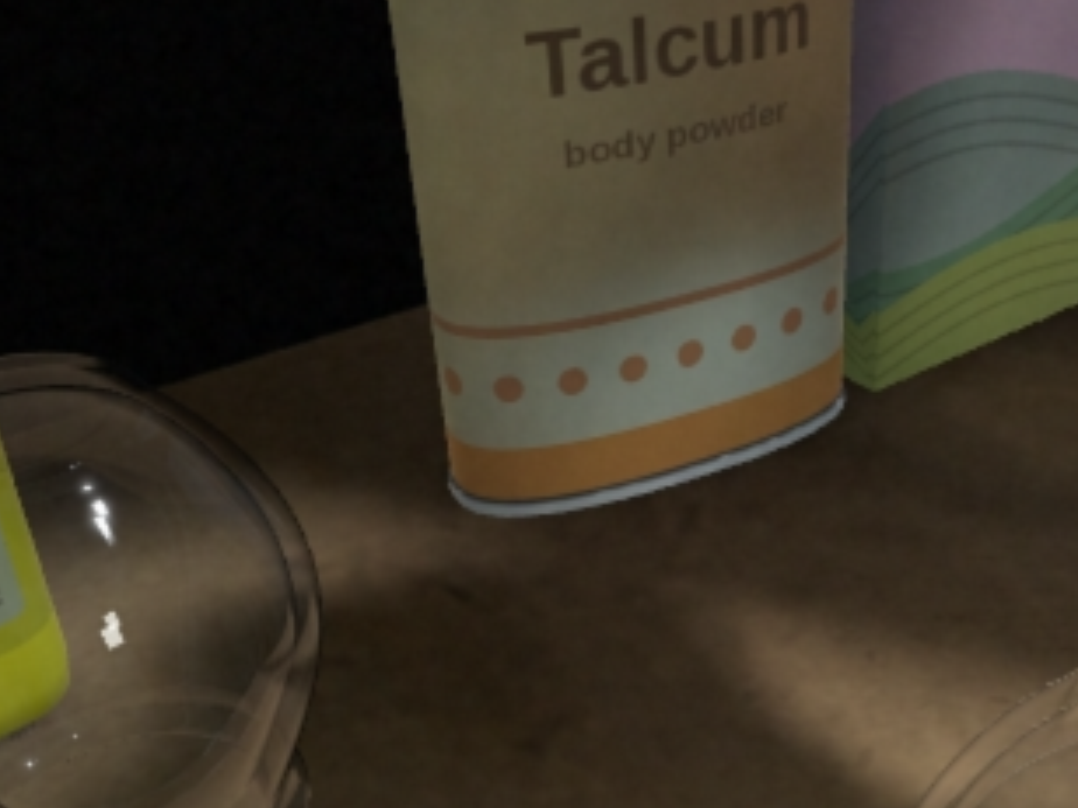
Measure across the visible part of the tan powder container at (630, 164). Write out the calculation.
True size ≈ 9.7 cm
Edge pixels: (409, 164), (847, 164)
Apparent size = 847 - 409 = 438 px
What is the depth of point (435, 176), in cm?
30.0
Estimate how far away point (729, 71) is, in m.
0.31
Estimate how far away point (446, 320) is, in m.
0.32
